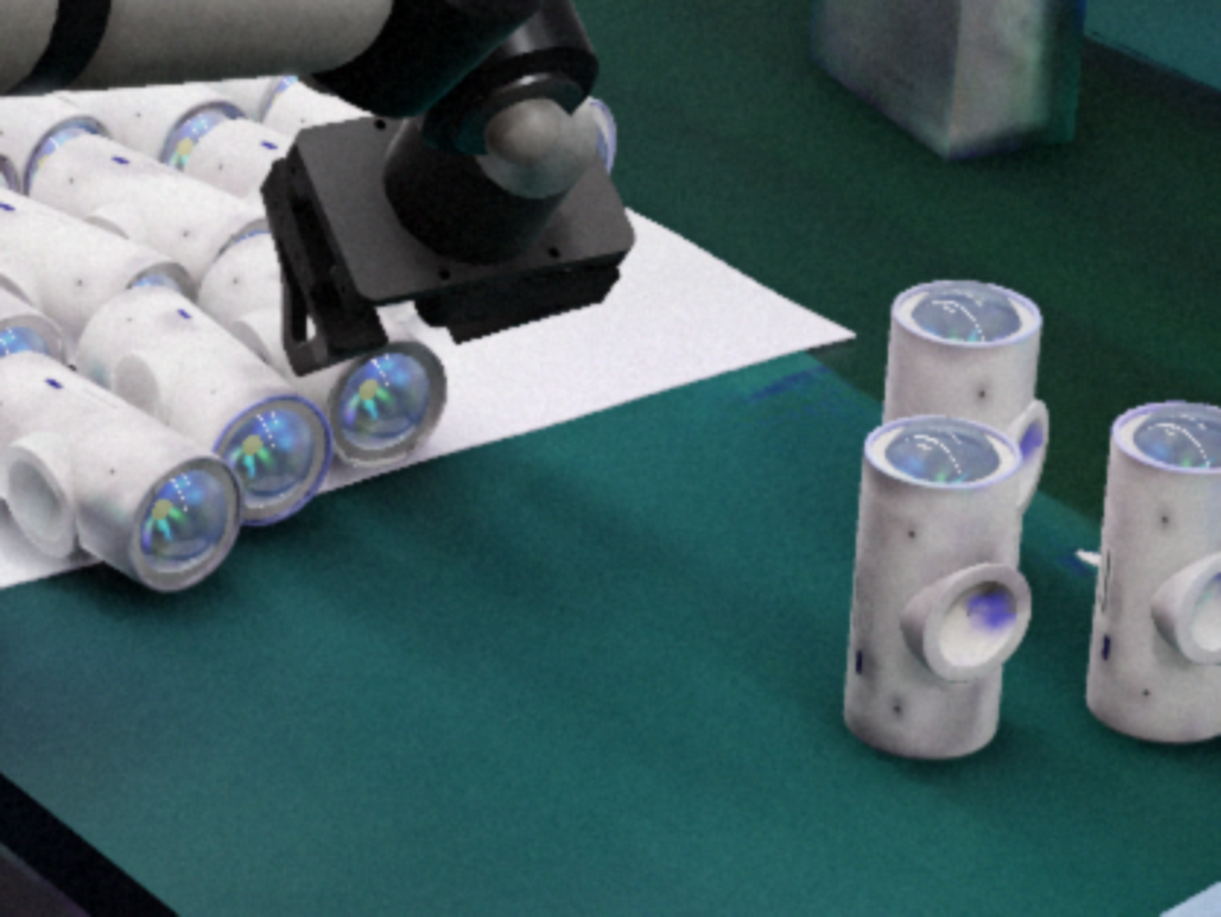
Input: Hey, how wide's the white cylinder @ (915, 512)?
Output: Approximately 5 cm.
Input: Depth of the white cylinder @ (915, 512) from the viewer?
Output: Approximately 154 cm.
Input: How long would the white cylinder @ (915, 512) be if I held it up to a ruler?
Output: Approximately 11 cm.
